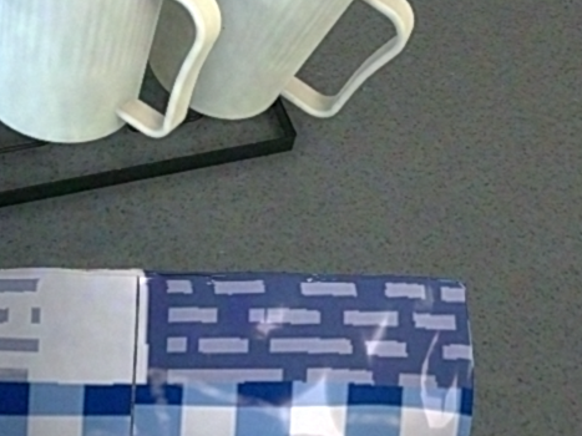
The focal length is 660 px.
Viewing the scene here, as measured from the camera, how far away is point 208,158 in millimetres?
372

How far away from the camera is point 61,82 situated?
0.27 metres

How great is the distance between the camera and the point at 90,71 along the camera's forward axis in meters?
0.27

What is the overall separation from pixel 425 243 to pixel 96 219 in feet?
0.58

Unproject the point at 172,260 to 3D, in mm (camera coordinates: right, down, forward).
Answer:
(-62, 22, 347)

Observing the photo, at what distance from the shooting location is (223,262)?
0.35 m

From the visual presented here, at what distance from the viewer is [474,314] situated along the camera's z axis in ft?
1.20

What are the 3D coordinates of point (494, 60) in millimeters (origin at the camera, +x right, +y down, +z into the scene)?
(133, -107, 465)

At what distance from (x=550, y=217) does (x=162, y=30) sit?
0.24 m

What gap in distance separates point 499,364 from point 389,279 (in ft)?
0.98

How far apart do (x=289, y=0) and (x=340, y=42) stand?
0.19m

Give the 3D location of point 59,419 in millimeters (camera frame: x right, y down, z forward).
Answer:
(-23, 20, 67)

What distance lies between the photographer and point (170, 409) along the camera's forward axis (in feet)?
0.23

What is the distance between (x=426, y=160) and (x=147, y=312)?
0.36 m

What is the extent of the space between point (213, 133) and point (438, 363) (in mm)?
330

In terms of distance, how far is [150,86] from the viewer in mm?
404

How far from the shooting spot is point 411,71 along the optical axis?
0.45 meters

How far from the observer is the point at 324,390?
2.83 inches
